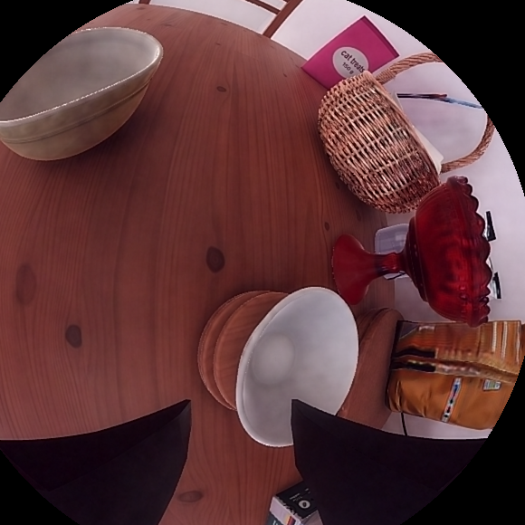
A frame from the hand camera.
> How does the arm need to move the fingertips, in the gripper frame, to reach the brown wicker basket near (429, 163) in cm? Reply in plain English.
Should be 18.0 cm right, 16.1 cm up and 3.6 cm forward.
> I need the offset from my fingertips to the white bowl near (271, 364) along my own left/right, up/down and forward/back axes. [cm] Reply in plain English.
The fingertips need to go 1.9 cm right, 0.0 cm up and 6.1 cm forward.
> The red glass footed bowl near (441, 227) vs the wooden coaster near (209, 350), closer to tool tip? Reply in plain English.
The wooden coaster is closer.
> Is the point at (173, 403) within a radius of 5 cm around the gripper fingertips? (Y/N)
N.
